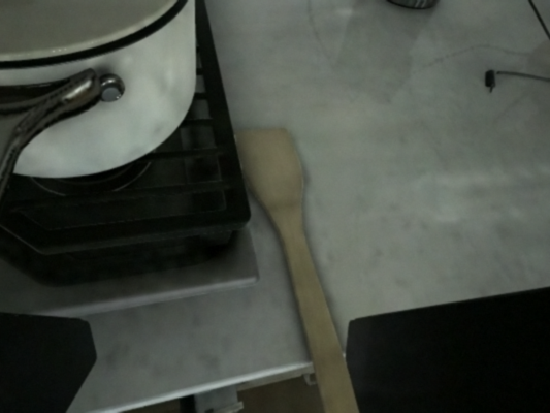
(1) From the camera, how far is the wooden spatula seen at (269, 156)?
A) 18.0 centimeters
B) 35.4 centimeters
Solution: B
(2) Of the surface at (433, 225) and the black stove grate seen at (130, 230), which one is farther from the camera?
A) the surface at (433, 225)
B) the black stove grate seen at (130, 230)
Solution: A
(3) Roughly how far is the wooden spatula seen at (269, 156) from the black stove grate seen at (130, 230) in the actual scene?
A) 31.5 centimeters
B) 16.3 centimeters
C) 4.4 centimeters
D) 8.4 centimeters
Solution: B
(4) Now determine: the surface at (370, 390) or the surface at (88, 237), which is farther from the camera?
A) the surface at (370, 390)
B) the surface at (88, 237)
Solution: B
